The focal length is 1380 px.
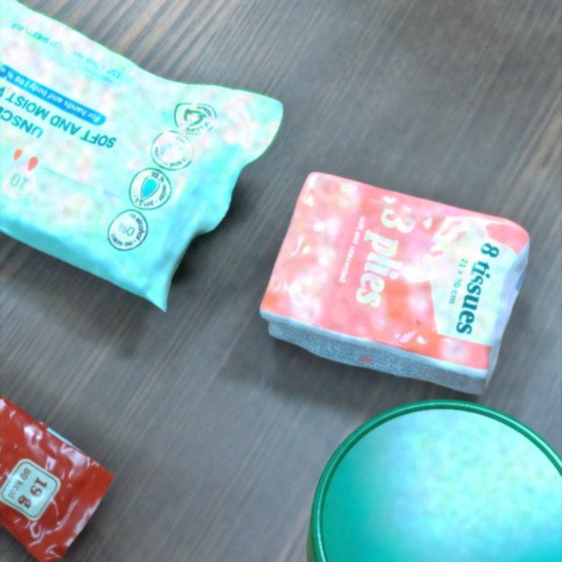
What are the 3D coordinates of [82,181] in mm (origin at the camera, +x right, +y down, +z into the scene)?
(-64, -32, 444)

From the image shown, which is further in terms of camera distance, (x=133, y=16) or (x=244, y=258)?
(x=133, y=16)

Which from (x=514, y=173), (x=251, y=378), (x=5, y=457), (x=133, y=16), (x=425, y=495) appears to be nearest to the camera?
(x=425, y=495)

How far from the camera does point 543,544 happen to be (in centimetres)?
32.5

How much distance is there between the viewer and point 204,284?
0.456m

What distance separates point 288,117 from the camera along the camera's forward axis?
0.491m

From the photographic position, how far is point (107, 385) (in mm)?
437

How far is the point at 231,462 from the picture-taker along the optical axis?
0.425 m

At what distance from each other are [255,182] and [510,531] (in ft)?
0.616

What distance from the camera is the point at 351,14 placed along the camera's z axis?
51.4 cm

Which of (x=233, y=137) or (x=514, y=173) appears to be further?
(x=514, y=173)

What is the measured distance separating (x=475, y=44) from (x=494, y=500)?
0.747ft

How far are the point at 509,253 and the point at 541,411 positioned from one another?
0.169ft

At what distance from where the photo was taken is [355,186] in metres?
0.436

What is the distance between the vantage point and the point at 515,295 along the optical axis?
433 millimetres

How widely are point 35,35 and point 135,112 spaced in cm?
4.7

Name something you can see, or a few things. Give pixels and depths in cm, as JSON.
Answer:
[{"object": "wet wipes packet", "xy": [171, 155], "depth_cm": 44.2}]

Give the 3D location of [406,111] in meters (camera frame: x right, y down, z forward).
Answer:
(0.045, -0.061, 0.493)
